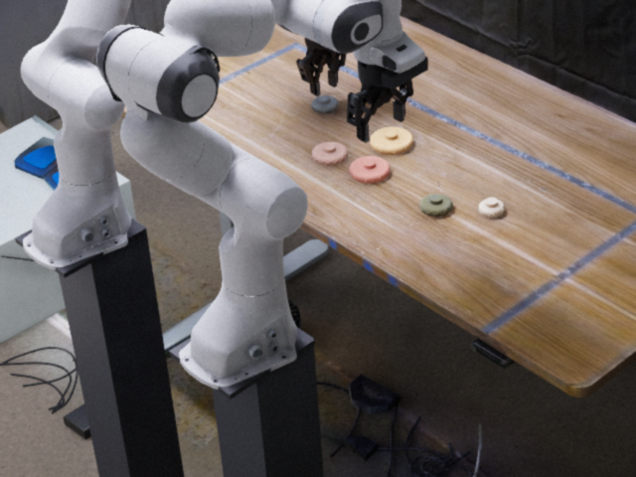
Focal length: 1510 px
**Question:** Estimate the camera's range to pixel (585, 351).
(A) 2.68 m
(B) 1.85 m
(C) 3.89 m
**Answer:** A

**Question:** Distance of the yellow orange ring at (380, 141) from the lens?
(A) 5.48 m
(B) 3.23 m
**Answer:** B

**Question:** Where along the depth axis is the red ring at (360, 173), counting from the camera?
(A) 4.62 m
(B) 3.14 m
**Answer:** B

